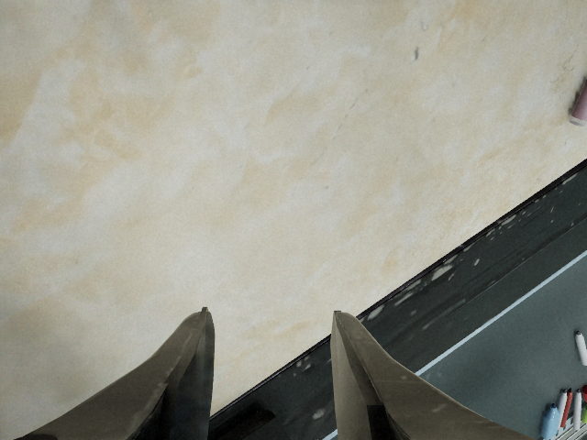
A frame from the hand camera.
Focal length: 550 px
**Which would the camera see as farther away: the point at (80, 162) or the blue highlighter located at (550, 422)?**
The blue highlighter located at (550, 422)

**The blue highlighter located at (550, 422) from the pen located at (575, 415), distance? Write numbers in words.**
Seventy-eight millimetres

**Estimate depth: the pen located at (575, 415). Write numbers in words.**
Seven hundred fifty-seven millimetres

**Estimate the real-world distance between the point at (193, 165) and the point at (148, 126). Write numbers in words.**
Thirty millimetres

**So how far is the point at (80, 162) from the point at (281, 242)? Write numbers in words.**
One hundred twenty-one millimetres

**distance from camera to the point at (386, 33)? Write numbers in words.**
Two hundred seventy-three millimetres

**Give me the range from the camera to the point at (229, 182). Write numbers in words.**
Two hundred seventy-three millimetres

